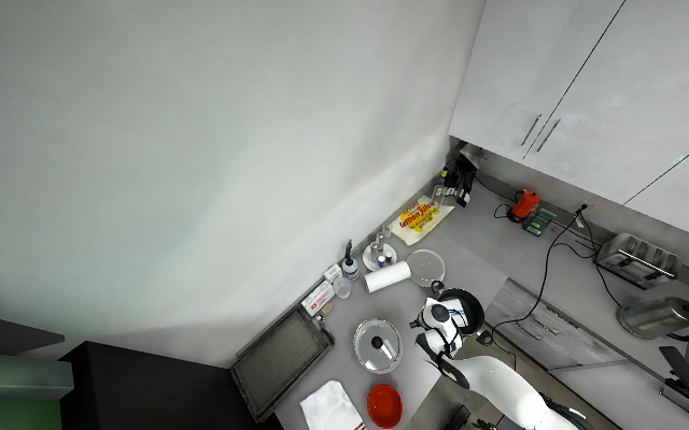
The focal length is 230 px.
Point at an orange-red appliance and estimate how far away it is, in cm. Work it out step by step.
Pixel: (521, 208)
Edge pixels: (510, 221), (531, 191)
Size in the image = √((531 − 510)² + (221 − 191)²) = 37 px
Actual size ≈ 24.5 cm
Distance = focal length × actual size / size in the image = 230 × 24.5 / 37 = 152.3 cm
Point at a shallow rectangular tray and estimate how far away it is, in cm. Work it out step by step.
Pixel: (285, 358)
Edge pixels: (259, 343), (292, 381)
Size in the image = √((292 − 259)² + (381 − 343)²) = 50 px
Actual size ≈ 27.8 cm
Distance = focal length × actual size / size in the image = 230 × 27.8 / 50 = 127.9 cm
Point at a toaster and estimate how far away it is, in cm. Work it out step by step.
Pixel: (640, 268)
Edge pixels: (629, 282), (648, 242)
Size in the image = √((648 − 629)² + (282 − 242)²) = 44 px
Actual size ≈ 25.2 cm
Distance = focal length × actual size / size in the image = 230 × 25.2 / 44 = 131.7 cm
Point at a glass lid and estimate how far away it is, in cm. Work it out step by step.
Pixel: (378, 346)
Edge pixels: (353, 344), (400, 344)
Size in the image = 400 − 353 = 47 px
Actual size ≈ 24.8 cm
Distance = focal length × actual size / size in the image = 230 × 24.8 / 47 = 121.4 cm
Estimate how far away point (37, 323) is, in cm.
53.6
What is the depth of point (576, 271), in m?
1.444
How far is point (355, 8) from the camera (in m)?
0.652
